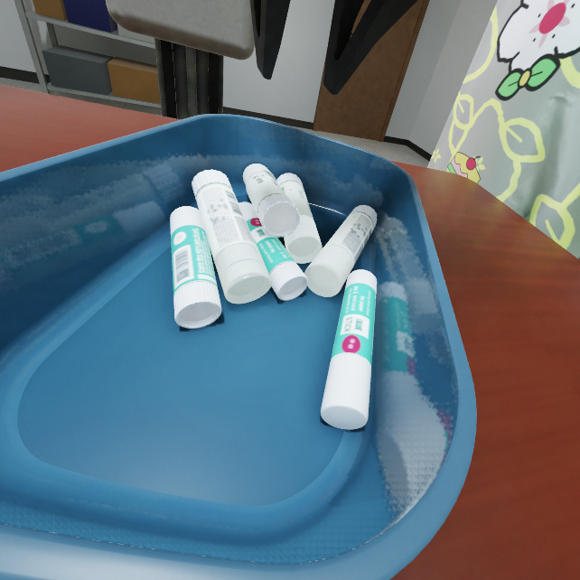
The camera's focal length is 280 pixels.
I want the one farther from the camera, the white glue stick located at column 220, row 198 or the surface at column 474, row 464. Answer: The white glue stick located at column 220, row 198
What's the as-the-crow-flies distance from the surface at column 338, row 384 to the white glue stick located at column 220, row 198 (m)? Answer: About 0.127 metres
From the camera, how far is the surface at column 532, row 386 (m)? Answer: About 0.144 metres
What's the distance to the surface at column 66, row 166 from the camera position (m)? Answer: About 0.127 metres
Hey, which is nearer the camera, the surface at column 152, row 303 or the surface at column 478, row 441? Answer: The surface at column 478, row 441
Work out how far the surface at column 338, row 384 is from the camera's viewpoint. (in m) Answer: About 0.117 metres
